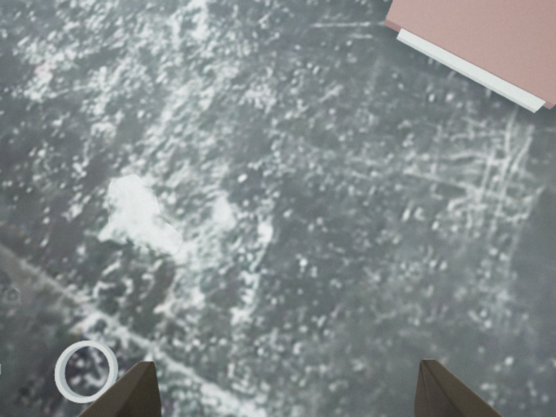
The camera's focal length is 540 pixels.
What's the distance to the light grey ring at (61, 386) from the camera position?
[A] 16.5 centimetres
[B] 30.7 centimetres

A

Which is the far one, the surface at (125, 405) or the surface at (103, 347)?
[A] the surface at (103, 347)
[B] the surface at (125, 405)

A

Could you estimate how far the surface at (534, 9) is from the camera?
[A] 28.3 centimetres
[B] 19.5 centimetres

B

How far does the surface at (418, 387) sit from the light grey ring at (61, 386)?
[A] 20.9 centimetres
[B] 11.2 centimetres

B

